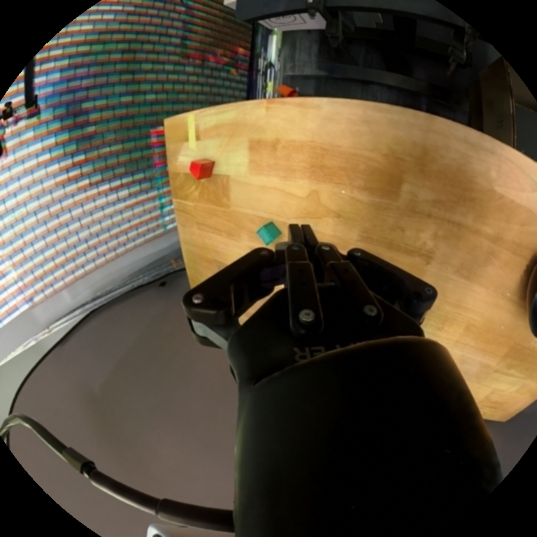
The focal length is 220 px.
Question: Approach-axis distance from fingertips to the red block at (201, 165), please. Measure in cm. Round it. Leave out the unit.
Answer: 28

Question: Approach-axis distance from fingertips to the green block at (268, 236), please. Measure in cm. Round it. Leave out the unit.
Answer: 21

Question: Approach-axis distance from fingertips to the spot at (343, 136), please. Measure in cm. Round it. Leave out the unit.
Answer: 17

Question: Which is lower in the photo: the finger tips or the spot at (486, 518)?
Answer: the spot at (486, 518)

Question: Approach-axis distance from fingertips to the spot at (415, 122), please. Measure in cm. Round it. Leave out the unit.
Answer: 11

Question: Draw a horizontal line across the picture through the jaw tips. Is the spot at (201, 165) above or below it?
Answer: above

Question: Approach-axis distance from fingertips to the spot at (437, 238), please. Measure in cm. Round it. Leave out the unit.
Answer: 8

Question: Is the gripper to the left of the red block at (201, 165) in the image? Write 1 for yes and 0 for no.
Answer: 0

